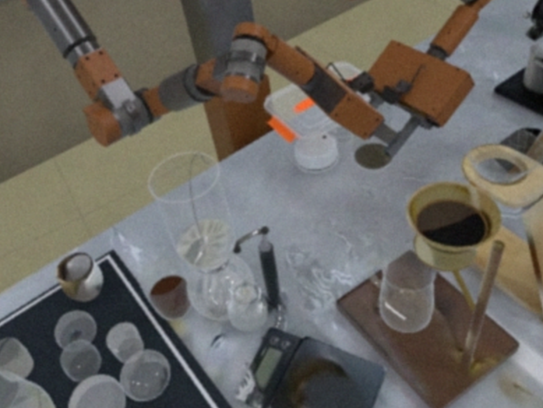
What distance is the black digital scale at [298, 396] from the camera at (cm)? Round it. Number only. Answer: 76
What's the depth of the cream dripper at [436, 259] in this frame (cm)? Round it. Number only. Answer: 73
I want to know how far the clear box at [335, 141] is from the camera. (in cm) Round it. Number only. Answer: 104
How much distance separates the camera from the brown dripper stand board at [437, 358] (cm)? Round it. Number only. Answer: 78
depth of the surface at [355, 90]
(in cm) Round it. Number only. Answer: 80
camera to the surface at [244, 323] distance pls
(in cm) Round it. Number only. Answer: 85
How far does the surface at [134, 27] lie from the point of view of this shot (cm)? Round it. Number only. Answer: 254
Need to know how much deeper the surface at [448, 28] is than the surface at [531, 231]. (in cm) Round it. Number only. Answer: 13
